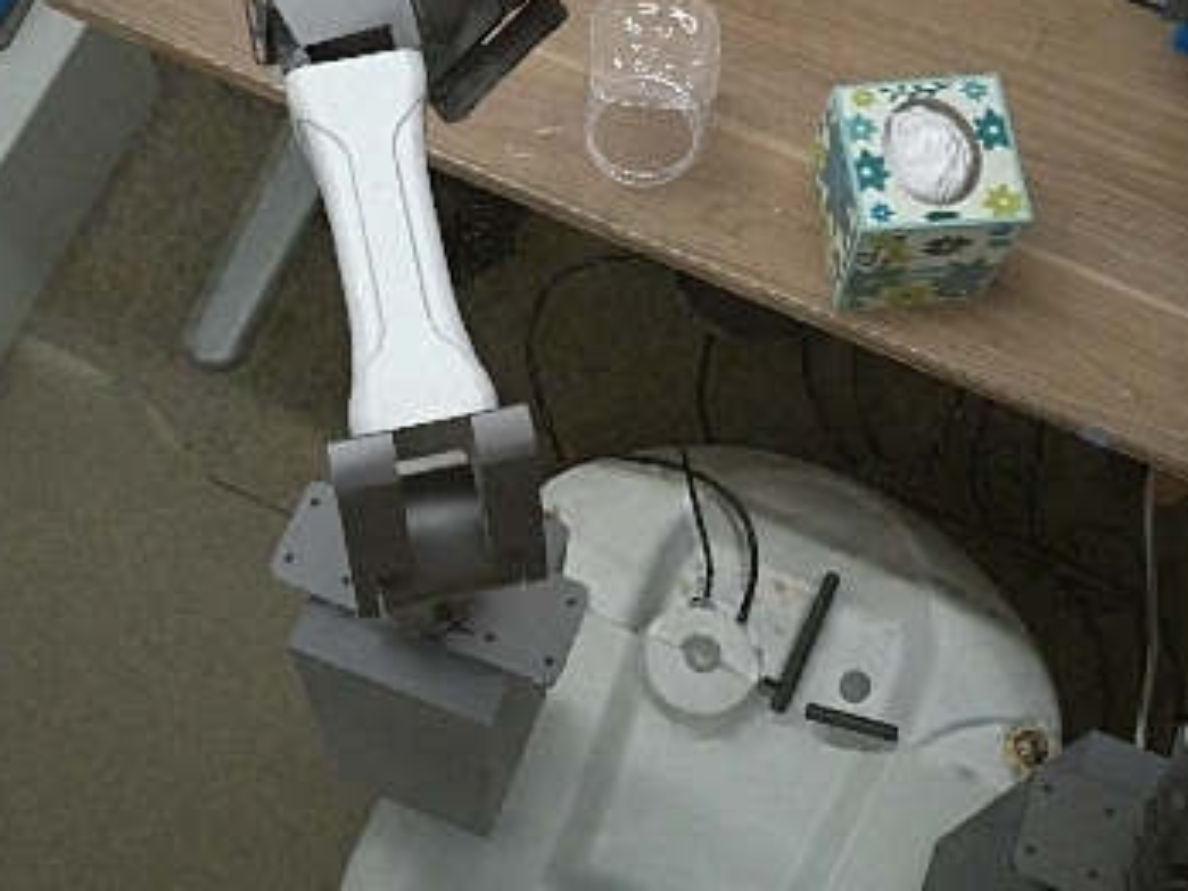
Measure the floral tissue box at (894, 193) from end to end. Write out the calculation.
True size ≈ 14.5 cm
Endpoints: (816, 202), (1023, 179)
Apparent size = √((1023 − 816)² + (202 − 179)²) = 208 px
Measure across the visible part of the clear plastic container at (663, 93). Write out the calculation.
True size ≈ 8.8 cm
Endpoints: (583, 81), (713, 99)
Apparent size = √((713 − 583)² + (99 − 81)²) = 131 px
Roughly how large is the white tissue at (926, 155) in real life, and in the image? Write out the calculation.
True size ≈ 6.7 cm
Endpoints: (881, 133), (969, 177)
Apparent size = √((969 − 881)² + (177 − 133)²) = 98 px
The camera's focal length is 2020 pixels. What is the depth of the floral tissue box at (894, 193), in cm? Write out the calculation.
Depth = focal length × true size ÷ apparent size = 2020 × 14.5 ÷ 208 = 140.8 cm
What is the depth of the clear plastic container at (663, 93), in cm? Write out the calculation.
Depth = focal length × true size ÷ apparent size = 2020 × 8.8 ÷ 131 = 135.7 cm
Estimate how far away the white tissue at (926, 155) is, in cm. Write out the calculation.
Depth = focal length × true size ÷ apparent size = 2020 × 6.7 ÷ 98 = 138.1 cm
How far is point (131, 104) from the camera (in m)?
2.338
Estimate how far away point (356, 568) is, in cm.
90.5
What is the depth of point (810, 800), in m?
1.785
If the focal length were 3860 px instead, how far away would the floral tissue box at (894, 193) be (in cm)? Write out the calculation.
Depth = focal length × true size ÷ apparent size = 3860 × 14.5 ÷ 208 = 269.1 cm
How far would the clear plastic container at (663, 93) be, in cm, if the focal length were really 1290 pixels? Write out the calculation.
Depth = focal length × true size ÷ apparent size = 1290 × 8.8 ÷ 131 = 86.7 cm
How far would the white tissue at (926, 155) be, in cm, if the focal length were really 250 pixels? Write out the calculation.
Depth = focal length × true size ÷ apparent size = 250 × 6.7 ÷ 98 = 17.1 cm
